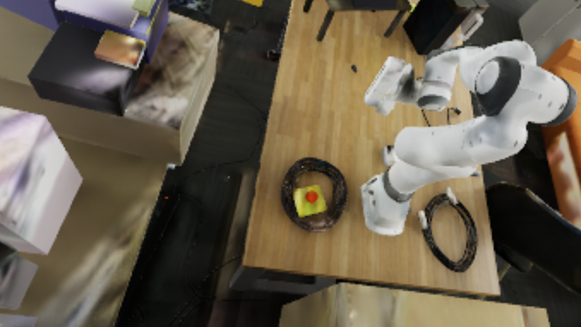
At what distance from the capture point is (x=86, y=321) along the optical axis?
91.2 cm

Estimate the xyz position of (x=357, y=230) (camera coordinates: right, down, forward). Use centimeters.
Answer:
(23.0, 22.1, 117.5)

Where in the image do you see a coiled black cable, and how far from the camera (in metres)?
(444, 262), 1.178 metres

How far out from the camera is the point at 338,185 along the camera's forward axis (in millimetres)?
1210

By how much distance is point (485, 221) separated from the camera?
130.8cm

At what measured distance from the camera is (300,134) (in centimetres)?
127.9

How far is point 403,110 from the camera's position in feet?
4.743

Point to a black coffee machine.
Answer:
[437,17]

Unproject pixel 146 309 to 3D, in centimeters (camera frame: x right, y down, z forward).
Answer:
(-56.3, 59.5, 163.4)

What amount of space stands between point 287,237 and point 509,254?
1185 mm

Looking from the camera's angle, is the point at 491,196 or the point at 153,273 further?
the point at 153,273

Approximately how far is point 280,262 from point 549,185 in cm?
248.6

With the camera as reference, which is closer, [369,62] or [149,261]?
[369,62]

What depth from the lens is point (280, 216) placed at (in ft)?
3.734

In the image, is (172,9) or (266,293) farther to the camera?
(172,9)

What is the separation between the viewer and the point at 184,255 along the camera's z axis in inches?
68.79

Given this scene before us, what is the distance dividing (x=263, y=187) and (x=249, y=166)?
33.11 inches

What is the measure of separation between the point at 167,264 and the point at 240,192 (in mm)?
456

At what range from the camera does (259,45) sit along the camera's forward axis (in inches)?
92.99
